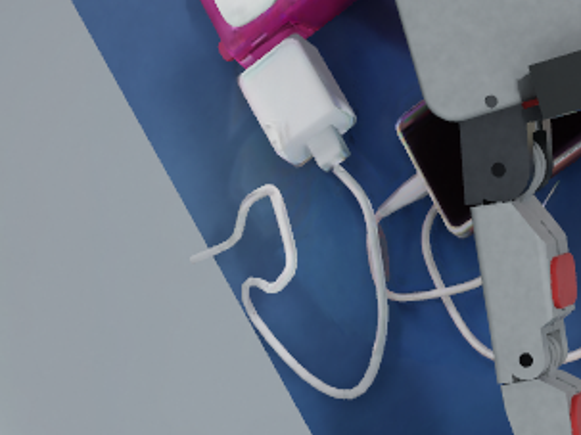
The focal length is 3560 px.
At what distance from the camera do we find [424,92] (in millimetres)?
1425

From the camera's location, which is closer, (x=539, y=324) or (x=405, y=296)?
(x=539, y=324)

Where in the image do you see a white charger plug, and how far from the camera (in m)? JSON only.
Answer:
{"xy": [296, 115], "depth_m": 1.843}

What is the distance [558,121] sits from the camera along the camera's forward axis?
5.812 ft

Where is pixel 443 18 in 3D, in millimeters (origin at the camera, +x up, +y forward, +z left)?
(79, 1419, -61)

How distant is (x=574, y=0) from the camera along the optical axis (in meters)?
1.402

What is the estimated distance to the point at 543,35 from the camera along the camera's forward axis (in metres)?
1.407

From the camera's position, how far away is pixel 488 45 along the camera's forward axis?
141.4 cm

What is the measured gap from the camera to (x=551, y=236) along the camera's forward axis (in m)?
1.430

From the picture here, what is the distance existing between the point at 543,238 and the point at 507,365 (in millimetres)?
53

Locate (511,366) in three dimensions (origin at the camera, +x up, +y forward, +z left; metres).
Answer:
(-0.060, 1.424, -0.088)

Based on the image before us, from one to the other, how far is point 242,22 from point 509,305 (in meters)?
0.482

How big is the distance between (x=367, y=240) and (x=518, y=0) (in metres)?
0.423

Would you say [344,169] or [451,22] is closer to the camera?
[451,22]

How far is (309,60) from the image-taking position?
1.852 m

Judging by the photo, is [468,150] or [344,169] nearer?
[468,150]

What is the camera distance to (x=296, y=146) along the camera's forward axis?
6.044 ft

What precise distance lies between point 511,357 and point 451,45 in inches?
5.01
